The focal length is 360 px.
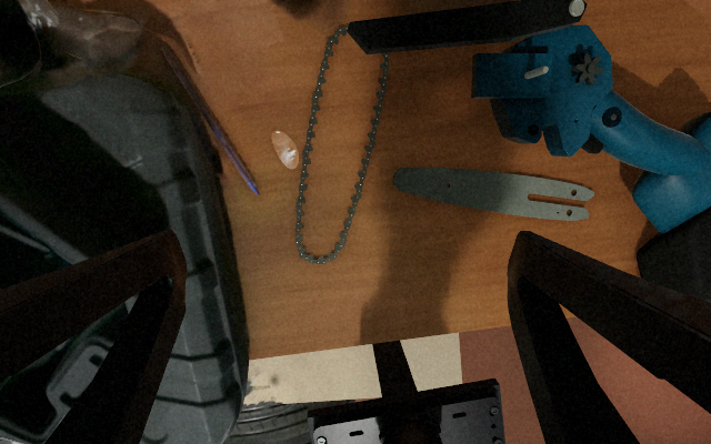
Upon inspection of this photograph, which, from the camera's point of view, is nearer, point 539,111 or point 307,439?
point 539,111

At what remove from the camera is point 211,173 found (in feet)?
1.08

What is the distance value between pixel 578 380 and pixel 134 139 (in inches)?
11.59

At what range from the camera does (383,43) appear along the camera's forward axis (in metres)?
0.22

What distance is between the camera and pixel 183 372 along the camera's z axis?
295mm

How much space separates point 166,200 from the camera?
27.2 cm

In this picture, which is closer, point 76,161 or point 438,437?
point 76,161

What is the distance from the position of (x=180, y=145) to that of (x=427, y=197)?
0.726ft

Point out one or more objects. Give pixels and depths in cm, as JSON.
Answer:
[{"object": "pen", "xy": [171, 61], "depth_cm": 31.1}, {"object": "chainsaw guide bar", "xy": [489, 185], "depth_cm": 34.5}, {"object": "saw chain", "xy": [351, 211], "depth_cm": 34.4}]

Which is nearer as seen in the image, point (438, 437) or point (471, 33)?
point (471, 33)

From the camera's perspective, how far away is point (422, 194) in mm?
344

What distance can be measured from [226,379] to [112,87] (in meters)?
0.25

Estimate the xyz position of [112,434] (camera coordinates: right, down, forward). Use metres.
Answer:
(-0.049, 0.043, 0.072)

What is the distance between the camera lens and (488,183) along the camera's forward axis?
345 mm

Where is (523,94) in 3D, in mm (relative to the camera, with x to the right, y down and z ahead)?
(116, -88, 247)

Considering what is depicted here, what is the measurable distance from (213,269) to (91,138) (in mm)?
132

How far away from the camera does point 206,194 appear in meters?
0.30

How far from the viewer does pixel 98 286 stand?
2.56 inches
